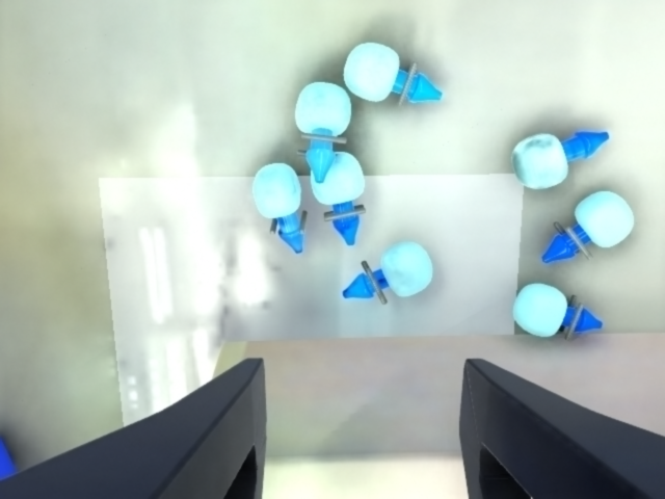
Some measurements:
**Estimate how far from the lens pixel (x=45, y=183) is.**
0.174 metres.

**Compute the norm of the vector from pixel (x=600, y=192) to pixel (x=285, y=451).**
0.098 metres.

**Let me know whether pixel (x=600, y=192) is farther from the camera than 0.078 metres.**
Yes.

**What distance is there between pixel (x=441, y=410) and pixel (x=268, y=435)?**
0.036 metres.

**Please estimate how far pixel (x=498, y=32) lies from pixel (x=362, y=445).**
0.100 metres.

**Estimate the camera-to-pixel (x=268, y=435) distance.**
0.138 metres.

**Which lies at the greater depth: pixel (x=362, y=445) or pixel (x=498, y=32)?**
Pixel (x=498, y=32).

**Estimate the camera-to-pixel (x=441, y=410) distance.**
0.146 metres.

